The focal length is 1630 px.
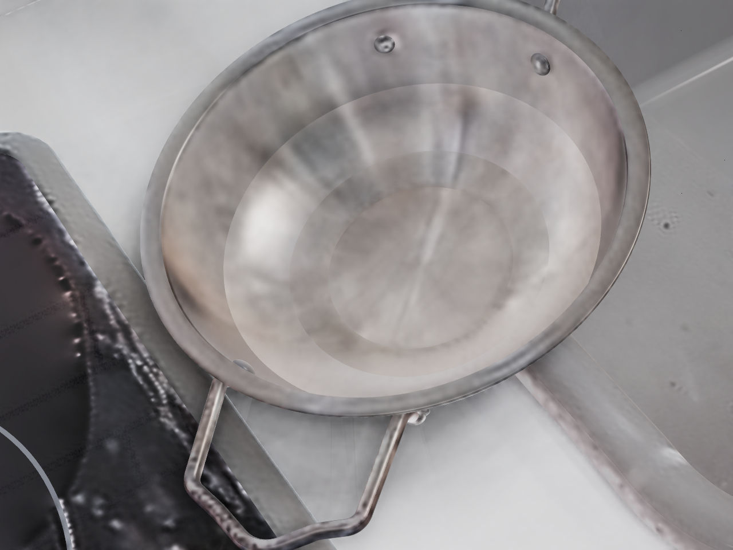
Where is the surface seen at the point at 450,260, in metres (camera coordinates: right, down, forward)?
(0.017, -0.003, 0.331)

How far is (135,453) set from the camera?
12.19 inches

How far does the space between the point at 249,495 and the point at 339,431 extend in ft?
0.08

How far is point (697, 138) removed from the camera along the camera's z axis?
443mm

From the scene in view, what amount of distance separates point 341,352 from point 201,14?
0.357 ft

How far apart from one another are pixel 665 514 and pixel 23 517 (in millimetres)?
118

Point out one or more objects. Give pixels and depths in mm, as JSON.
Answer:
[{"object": "silver metal pan", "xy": [309, 279], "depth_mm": 336}]

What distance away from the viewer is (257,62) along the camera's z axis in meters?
0.33

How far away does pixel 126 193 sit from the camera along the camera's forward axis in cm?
35.7

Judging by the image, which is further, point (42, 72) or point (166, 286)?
point (42, 72)

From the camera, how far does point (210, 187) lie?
0.33 meters

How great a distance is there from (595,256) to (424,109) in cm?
5.5

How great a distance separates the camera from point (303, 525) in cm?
29.7

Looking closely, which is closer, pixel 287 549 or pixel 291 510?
pixel 287 549

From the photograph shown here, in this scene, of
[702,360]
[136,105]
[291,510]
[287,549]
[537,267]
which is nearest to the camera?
[287,549]

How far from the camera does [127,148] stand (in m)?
0.36

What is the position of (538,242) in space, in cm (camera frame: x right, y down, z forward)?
(3.4, -0.7, 32.6)

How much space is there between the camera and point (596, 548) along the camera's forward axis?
0.971ft
